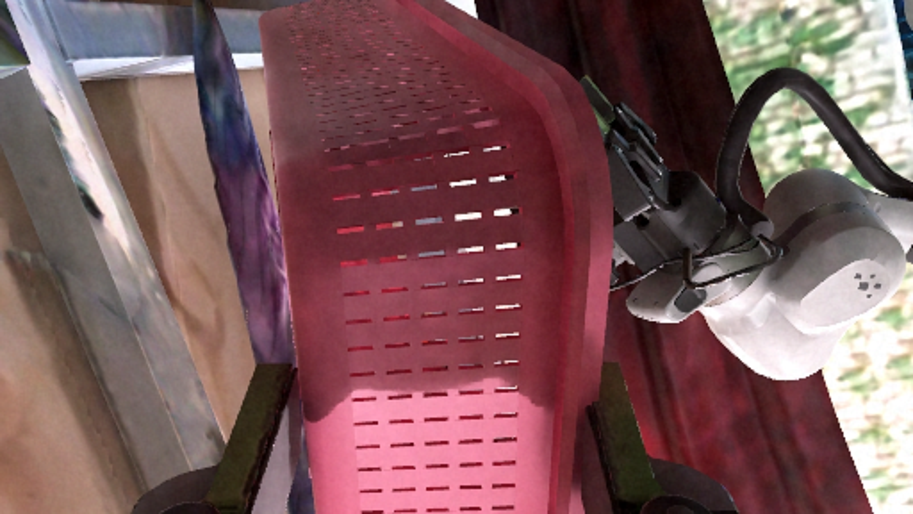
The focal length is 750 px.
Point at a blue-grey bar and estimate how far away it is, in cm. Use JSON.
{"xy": [81, 36], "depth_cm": 57.9}
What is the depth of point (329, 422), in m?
0.14
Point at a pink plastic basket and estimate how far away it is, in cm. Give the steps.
Pixel: (387, 370)
Edges: (285, 272), (613, 240)
Size in pixels = sqrt((613 - 285)^2 + (272 - 240)^2) = 330 px
True size ≈ 5.6 cm
Distance = focal length * true size / size in pixels = 750 * 5.6 / 330 = 12.7 cm
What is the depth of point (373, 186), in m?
0.13
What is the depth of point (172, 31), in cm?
67.5
